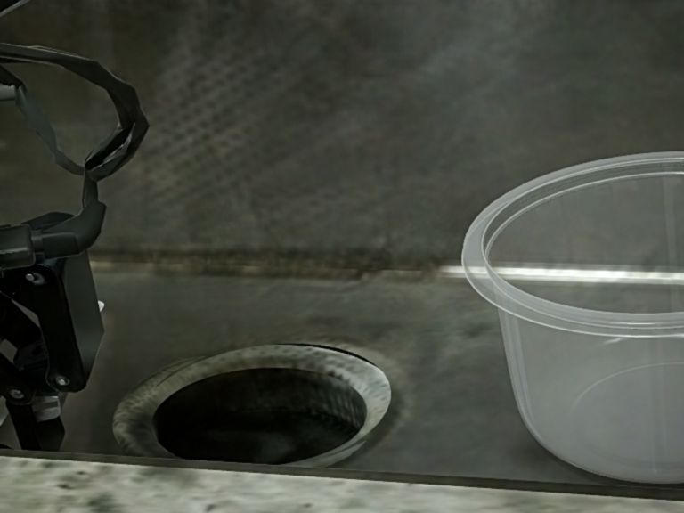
The depth of point (474, 416) is 31 inches.
The depth of point (622, 70) is 32 inches.
The depth of point (3, 146) is 36 inches.
The depth of point (284, 119) is 34 inches.
The depth of point (582, 135) is 33 inches.
The depth of point (207, 266) is 36 inches.
Looking through the camera, point (166, 244) is about 36 inches away.
From point (166, 244) to point (474, 416) it is 8 inches.
